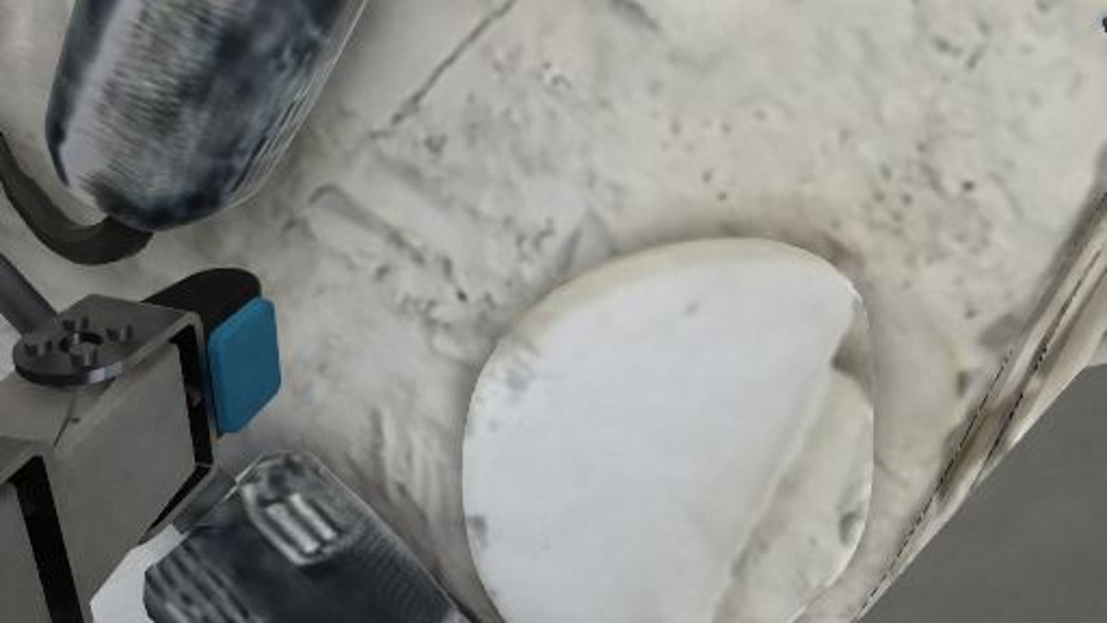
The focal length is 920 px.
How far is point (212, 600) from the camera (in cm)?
27.2
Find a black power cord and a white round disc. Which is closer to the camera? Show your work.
Black power cord: pixel (109, 249), depth ≈ 25.6 cm
White round disc: pixel (647, 446), depth ≈ 28.9 cm
Compare the depths: 25.6 < 28.9
Closer: black power cord
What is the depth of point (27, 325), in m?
0.262
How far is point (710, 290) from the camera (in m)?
0.266
